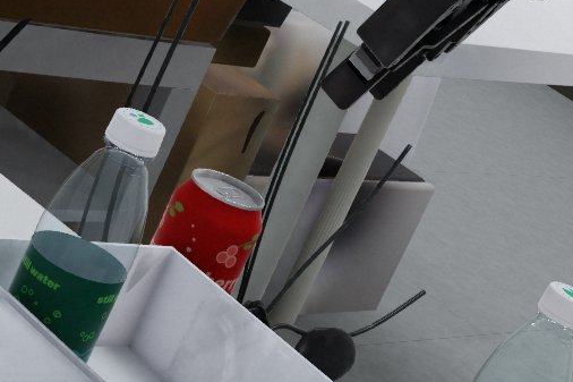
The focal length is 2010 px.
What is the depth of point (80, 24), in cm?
231.9
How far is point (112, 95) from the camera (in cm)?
282.8
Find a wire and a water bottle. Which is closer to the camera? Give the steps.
Wire: at (146, 107), depth ≈ 180.4 cm
Water bottle: at (82, 213), depth ≈ 115.2 cm
Depths: 115.2 < 180.4
Answer: water bottle
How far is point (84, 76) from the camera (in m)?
2.40
